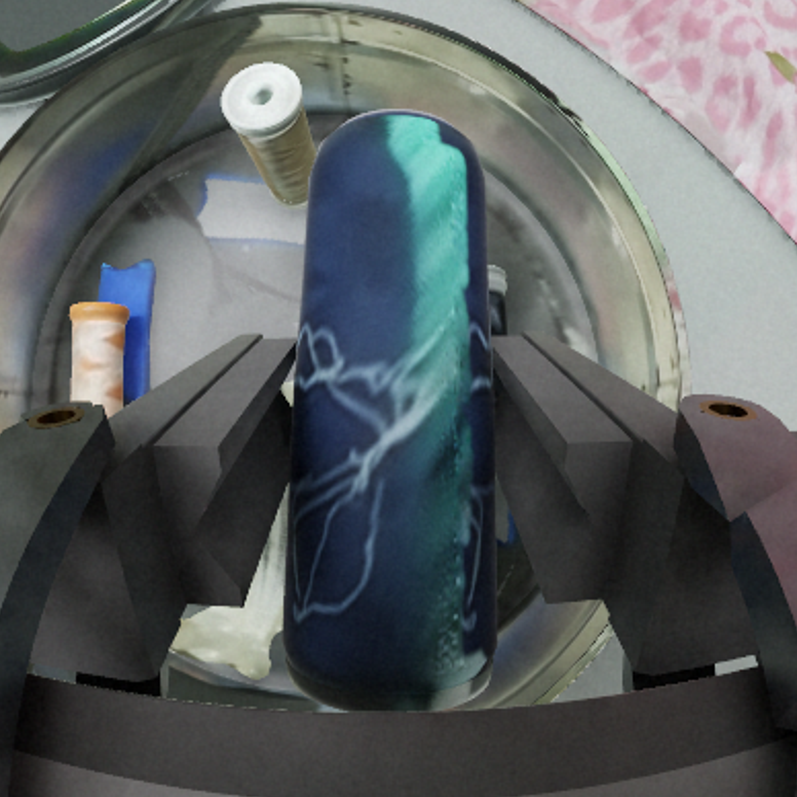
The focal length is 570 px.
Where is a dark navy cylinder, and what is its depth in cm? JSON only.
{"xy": [381, 551], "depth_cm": 8.3}
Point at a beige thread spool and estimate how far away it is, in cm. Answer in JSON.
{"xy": [259, 128], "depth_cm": 11.7}
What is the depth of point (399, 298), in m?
0.09
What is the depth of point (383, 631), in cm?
8.1
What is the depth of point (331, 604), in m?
0.08
